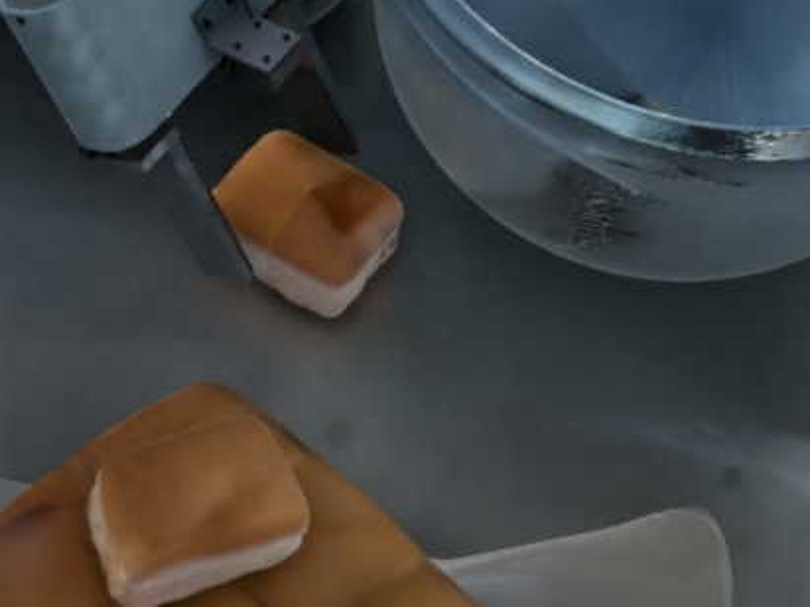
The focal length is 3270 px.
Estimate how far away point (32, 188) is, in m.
1.622
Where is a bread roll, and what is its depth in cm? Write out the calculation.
Position in the image: (302, 231)
Edge pixels: (237, 163), (372, 273)
Apparent span = sqrt((372 - 237)^2 + (273 - 163)^2) = 174 px
Physical span: about 8.5 cm
Depth = focal length * physical span / apparent span = 3270 * 8.5 / 174 = 159.7 cm
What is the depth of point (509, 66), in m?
1.452
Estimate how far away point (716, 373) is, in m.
1.619
